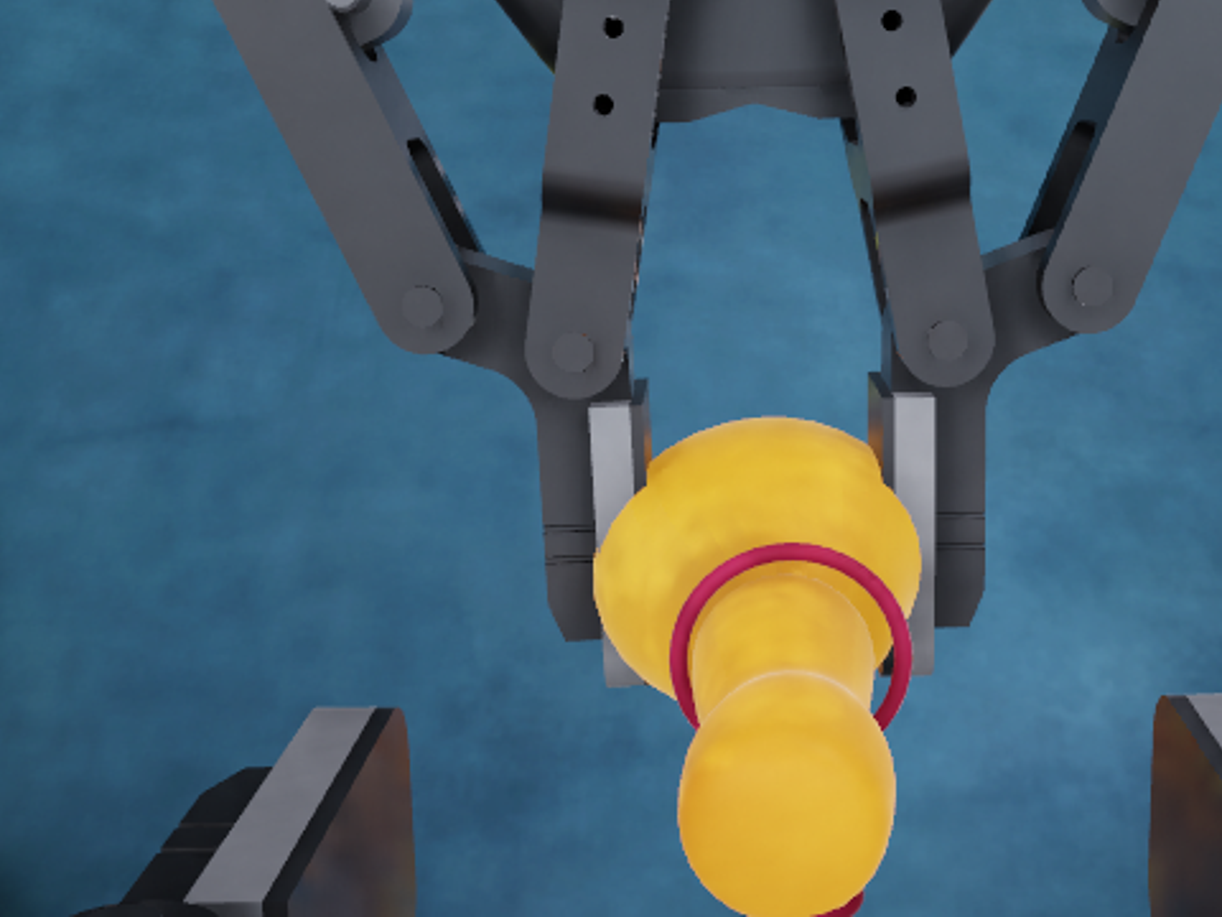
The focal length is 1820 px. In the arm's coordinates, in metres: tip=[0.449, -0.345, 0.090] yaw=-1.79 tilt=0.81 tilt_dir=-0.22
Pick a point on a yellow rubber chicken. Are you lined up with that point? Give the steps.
Yellow rubber chicken: pixel (693, 571)
Spot straight below the gripper: (780, 895)
Offset right in the picture ≈ -0.009 m
Offset up in the picture ≈ 0.047 m
Picture right, in the arm's axes = (cos(yaw), sin(yaw)) = (cos(-1.79), sin(-1.79)) = (-0.217, -0.976)
Picture up, in the arm's axes = (-sin(yaw), cos(yaw)) = (0.976, -0.217)
Move = offset right × picture right + offset up × picture up = -0.009 × (-0.217, -0.976) + 0.047 × (0.976, -0.217) = (0.048, -0.001) m
New position = tip + move = (0.449, -0.345) + (0.048, -0.001) = (0.497, -0.346) m
Distance to move = √(0.048² + (-0.001)²) = 0.048 m
Lined up (within 0.02 m)? 0.048 ≥ 0.02, so no
